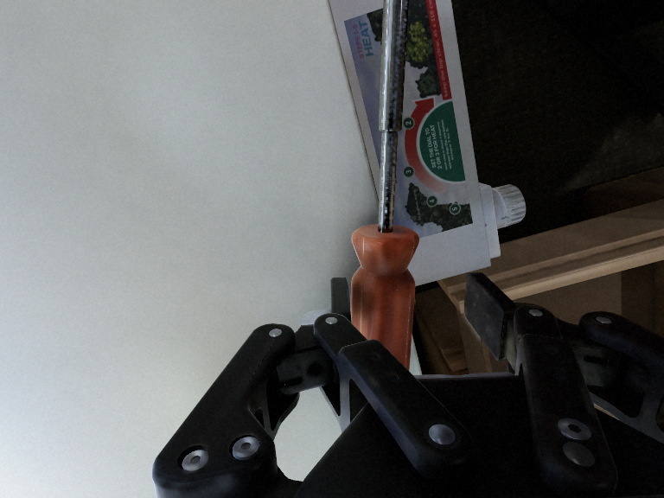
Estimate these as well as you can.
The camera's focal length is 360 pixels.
Input: From where the fingers are now, what move reaches point <201, 123>? Give all three directions. No need to be exact. Write numbers in words.
Output: Nine centimetres left, seven centimetres up, one centimetre forward
Input: Am I, at my fingertips, closer than 39 centimetres to point <456, 114>? Yes or no?
Output: Yes
Input: With depth held fixed, what translation aligns the gripper with point <162, 411>? No need to be exact. Write numbers in words.
Output: Thirteen centimetres left, eight centimetres down
